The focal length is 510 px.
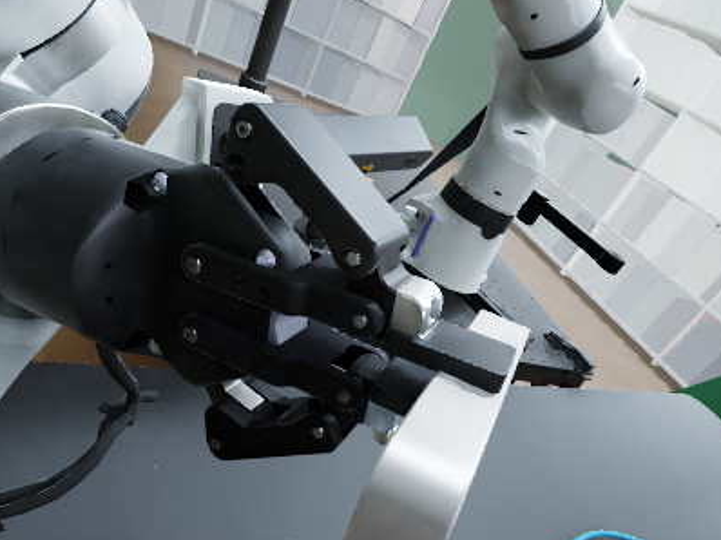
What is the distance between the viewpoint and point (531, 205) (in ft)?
3.184

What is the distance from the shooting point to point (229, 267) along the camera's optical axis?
16.1cm

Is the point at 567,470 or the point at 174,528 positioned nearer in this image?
the point at 174,528

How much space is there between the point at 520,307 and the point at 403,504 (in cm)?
92.3

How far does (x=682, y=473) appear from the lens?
745 millimetres

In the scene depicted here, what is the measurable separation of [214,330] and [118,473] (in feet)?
0.969

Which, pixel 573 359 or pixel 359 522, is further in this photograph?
pixel 573 359

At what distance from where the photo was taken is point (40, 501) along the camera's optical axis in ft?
0.718

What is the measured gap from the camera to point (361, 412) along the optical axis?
16.5cm

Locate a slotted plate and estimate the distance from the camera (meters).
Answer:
[394,506], 0.104 meters

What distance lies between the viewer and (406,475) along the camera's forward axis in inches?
4.20

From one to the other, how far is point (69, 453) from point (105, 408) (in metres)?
0.189

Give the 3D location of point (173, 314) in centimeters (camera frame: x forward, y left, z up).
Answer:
(18.7, 6.6, -1.7)

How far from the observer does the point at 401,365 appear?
17.0cm

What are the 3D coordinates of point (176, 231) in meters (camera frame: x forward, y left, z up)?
(0.176, 0.060, 0.012)

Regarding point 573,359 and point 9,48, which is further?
point 573,359

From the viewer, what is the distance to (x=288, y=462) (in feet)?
1.528

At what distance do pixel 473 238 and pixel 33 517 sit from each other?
60.1 cm
